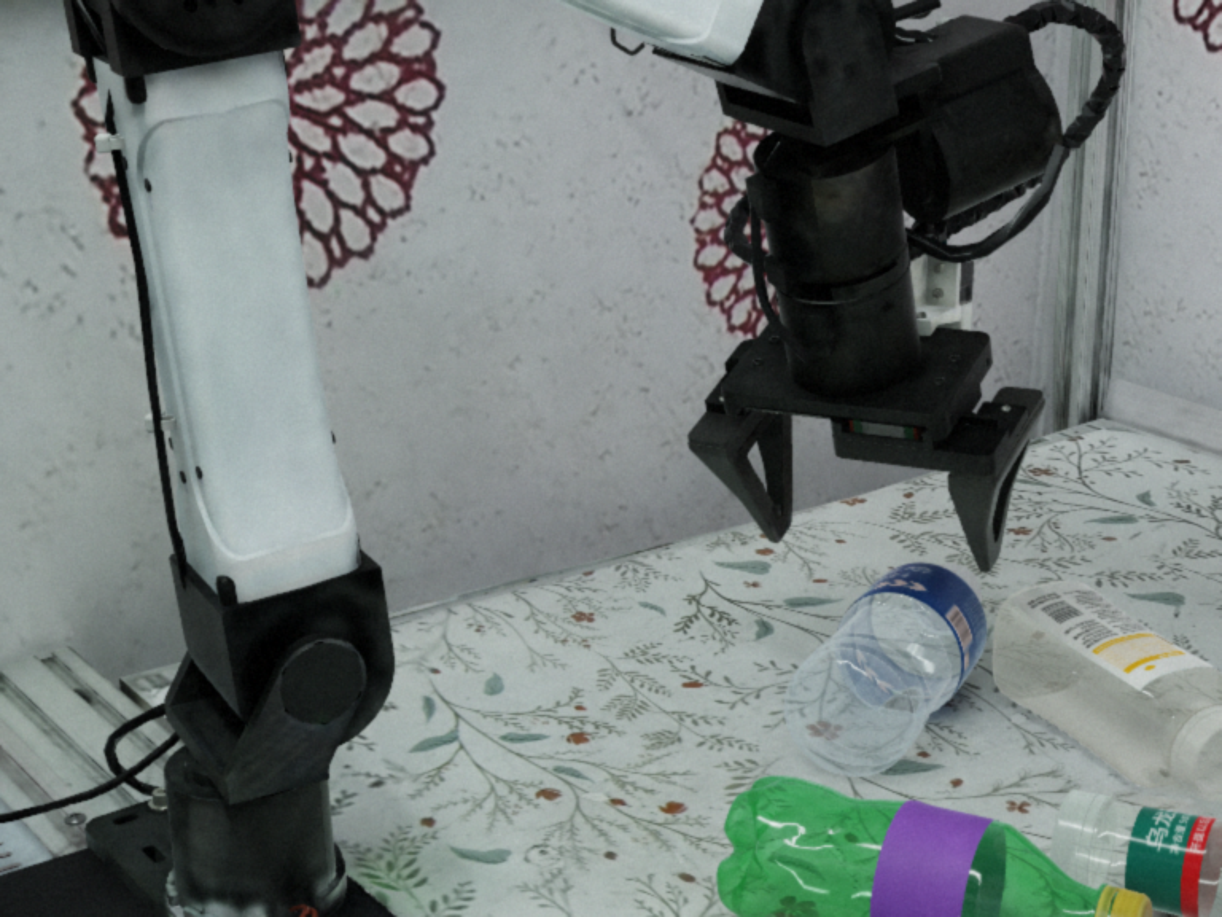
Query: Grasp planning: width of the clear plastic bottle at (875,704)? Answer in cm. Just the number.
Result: 5.7
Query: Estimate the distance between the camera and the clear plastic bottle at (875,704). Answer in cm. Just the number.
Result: 94.9
